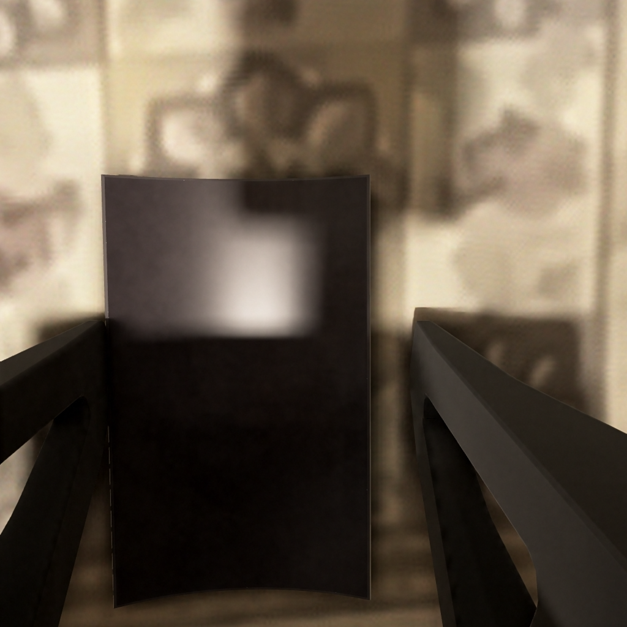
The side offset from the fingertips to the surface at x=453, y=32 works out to 0.04 metres right.
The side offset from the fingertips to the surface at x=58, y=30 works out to 0.04 metres left.
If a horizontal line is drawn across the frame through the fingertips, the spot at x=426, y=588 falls below it.
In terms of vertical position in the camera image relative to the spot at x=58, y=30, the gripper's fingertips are further down.
